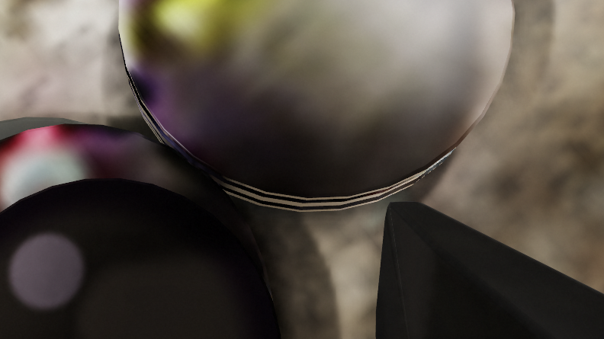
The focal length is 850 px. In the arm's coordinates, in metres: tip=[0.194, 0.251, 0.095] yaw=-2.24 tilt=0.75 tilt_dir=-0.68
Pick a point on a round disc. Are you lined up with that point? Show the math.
Round disc: at (299, 55)
Where the gripper would land if lowered vertically: (151, 271)
Gap right in the picture ≈ 0.015 m
Gap up in the picture ≈ 0.022 m
Picture right, in the arm's axes = (cos(yaw), sin(yaw)) = (cos(-2.24), sin(-2.24)) = (-0.620, -0.784)
Picture up, in the arm's axes = (-sin(yaw), cos(yaw)) = (0.784, -0.620)
Move = gap right × picture right + gap up × picture up = 0.015 × (-0.620, -0.784) + 0.022 × (0.784, -0.620) = (0.008, -0.025) m
Goal = tip + move = (0.194, 0.251) + (0.008, -0.025) = (0.202, 0.226) m
Distance to move = √(0.008² + (-0.025)²) = 0.026 m
Lined up (within 0.02 m)? 0.026 ≥ 0.02, so no
